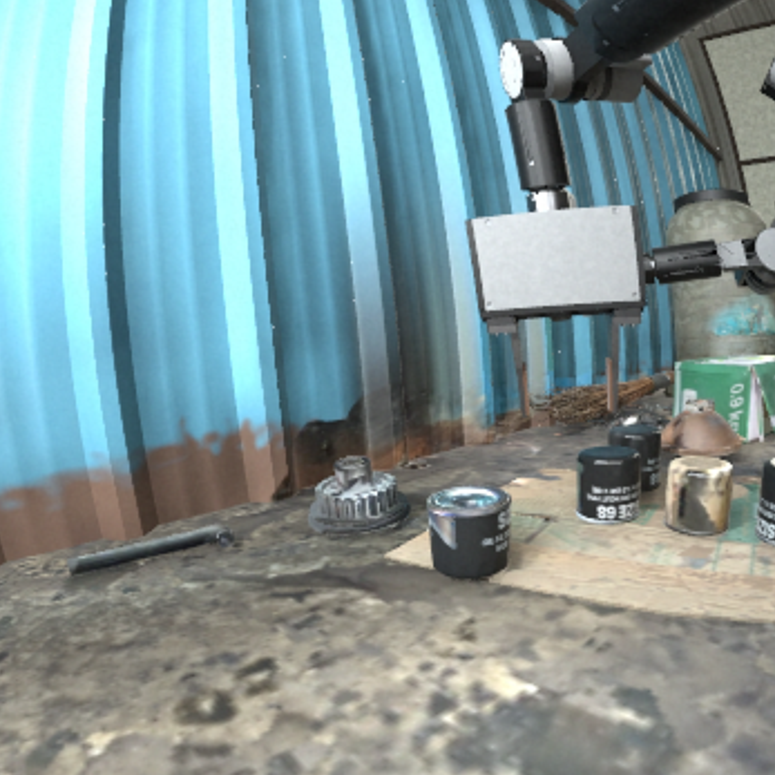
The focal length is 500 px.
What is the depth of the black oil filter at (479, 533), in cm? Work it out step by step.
True size ≈ 6.4 cm
Endpoints: (428, 533), (511, 533)
Apparent size = 511 − 428 = 83 px
Depth = focal length × true size ÷ apparent size = 500 × 6.4 ÷ 83 = 38.6 cm
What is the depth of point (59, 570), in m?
0.46
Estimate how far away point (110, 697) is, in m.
0.25
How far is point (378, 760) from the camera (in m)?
0.20
